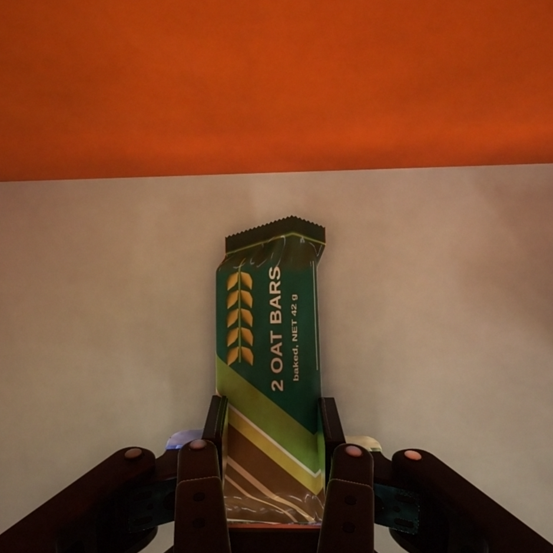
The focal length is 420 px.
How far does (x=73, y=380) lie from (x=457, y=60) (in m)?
0.225

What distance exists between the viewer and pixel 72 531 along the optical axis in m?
0.104

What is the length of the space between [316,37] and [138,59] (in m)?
0.067

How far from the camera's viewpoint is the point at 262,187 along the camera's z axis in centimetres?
24.4

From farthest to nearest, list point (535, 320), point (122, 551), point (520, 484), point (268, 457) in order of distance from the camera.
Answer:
point (535, 320), point (520, 484), point (268, 457), point (122, 551)

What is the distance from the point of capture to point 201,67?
0.537ft

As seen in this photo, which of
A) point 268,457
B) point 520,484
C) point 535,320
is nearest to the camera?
point 268,457

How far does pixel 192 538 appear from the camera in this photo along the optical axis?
9.3cm

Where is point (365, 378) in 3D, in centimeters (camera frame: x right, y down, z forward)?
(4.4, 5.1, 21.1)

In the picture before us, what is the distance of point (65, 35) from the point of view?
0.482 feet

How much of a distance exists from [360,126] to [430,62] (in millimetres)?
46

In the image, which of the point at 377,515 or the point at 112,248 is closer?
the point at 377,515

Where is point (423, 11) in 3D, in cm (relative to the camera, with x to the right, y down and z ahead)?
(4.9, -8.9, 14.1)

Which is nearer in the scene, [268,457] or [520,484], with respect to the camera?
[268,457]

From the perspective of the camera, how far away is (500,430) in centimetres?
20.2

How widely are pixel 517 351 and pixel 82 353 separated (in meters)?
0.221

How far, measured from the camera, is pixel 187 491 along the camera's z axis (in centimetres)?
10.8

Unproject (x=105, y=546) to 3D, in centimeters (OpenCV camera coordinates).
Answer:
(-4.9, 7.8, 12.4)

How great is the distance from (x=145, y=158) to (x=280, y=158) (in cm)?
7.3

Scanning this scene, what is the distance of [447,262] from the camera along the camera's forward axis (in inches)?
9.00

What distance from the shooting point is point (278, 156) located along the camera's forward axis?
0.229 meters

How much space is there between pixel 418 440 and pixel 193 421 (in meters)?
0.108

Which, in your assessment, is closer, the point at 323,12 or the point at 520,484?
the point at 323,12
